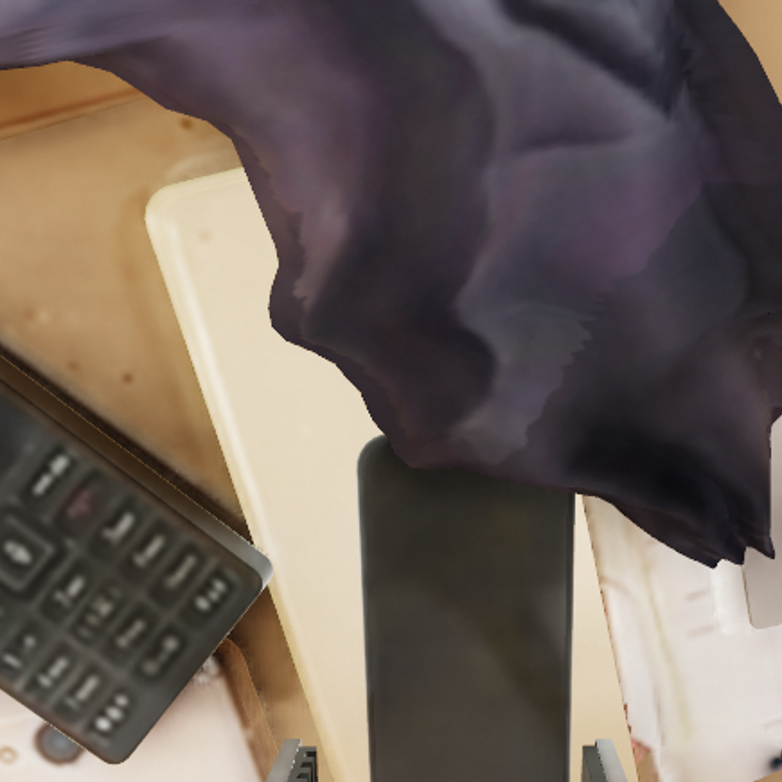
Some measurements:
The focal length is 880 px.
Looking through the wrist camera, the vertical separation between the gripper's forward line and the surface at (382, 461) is 7 centimetres up.
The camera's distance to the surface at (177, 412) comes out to 20 centimetres.
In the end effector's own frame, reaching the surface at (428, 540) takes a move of 0 centimetres to the left, 5 centimetres up and 1 centimetre forward.
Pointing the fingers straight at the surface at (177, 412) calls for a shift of 6 centimetres to the left and 8 centimetres up.
